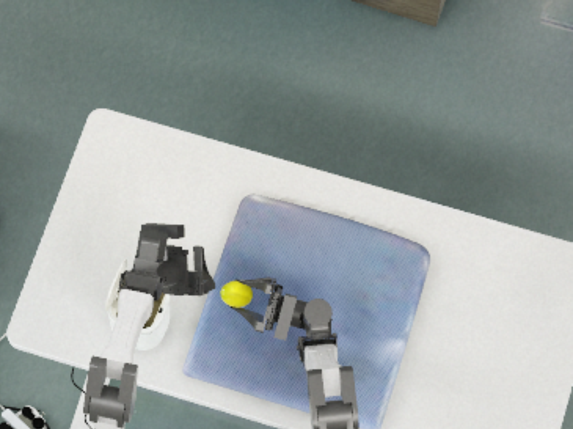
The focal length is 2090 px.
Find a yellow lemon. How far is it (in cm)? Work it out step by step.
Position in the image: (233, 289)
Edges: (221, 288), (251, 300)
Apparent size = sqrt((251 - 221)**2 + (300 - 288)**2) = 32 px
Actual size ~ 7.0 cm
Distance = focal length * actual size / apparent size = 2090 * 7.0 / 32 = 457.2 cm
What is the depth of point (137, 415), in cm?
517.2
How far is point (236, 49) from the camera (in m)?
5.53
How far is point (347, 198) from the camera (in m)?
4.62
